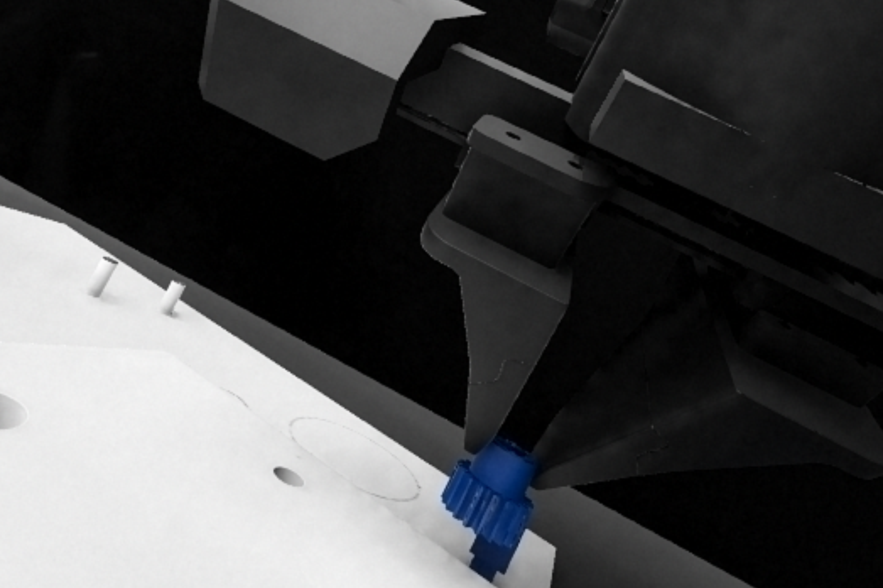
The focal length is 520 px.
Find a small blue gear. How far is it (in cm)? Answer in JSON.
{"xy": [500, 490], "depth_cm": 13.2}
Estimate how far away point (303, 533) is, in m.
0.120
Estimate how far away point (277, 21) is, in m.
0.084
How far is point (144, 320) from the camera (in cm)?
25.9
